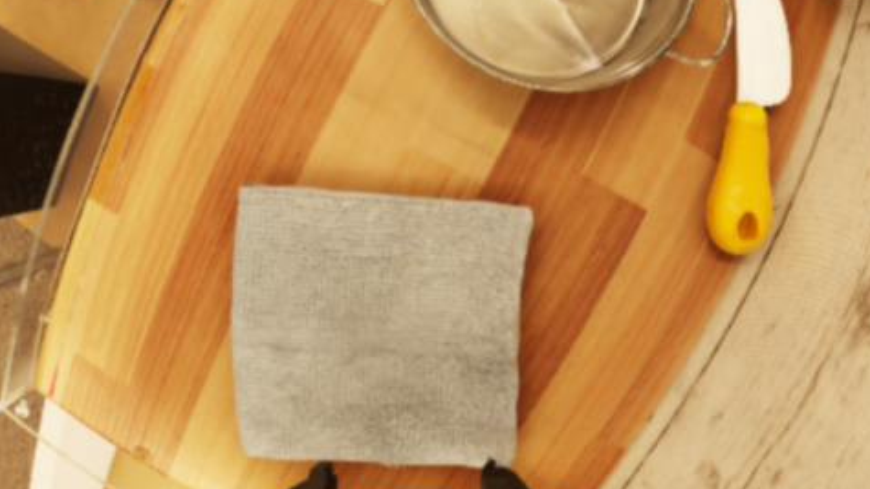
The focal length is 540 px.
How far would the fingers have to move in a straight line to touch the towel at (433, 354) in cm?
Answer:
about 4.8 centimeters
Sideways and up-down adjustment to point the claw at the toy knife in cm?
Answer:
13.2 centimeters right, 14.4 centimeters up
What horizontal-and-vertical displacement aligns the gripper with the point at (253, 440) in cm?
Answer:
5.8 centimeters left, 0.8 centimeters up
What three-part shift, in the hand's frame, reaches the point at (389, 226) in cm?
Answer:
0.6 centimeters left, 9.0 centimeters up, 1.2 centimeters forward
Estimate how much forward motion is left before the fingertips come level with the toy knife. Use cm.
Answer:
about 1.0 centimeters
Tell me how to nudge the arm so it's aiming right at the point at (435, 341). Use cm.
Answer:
0.9 centimeters right, 4.8 centimeters up
